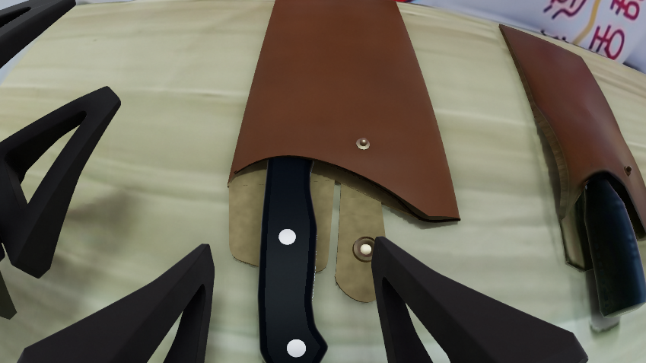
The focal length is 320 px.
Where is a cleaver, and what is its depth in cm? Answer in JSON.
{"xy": [281, 259], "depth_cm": 13.3}
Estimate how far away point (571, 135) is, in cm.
16.7
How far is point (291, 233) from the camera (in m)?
0.140
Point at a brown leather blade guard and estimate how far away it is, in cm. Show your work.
Position in the image: (305, 97)
Endpoints: (242, 117), (449, 169)
Span in the image = √((449 − 242)² + (169 − 117)²) = 213 px
Actual span ≈ 12.1 cm
Distance = focal length × actual span / span in the image = 320 × 12.1 / 213 = 18.2 cm
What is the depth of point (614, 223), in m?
0.119
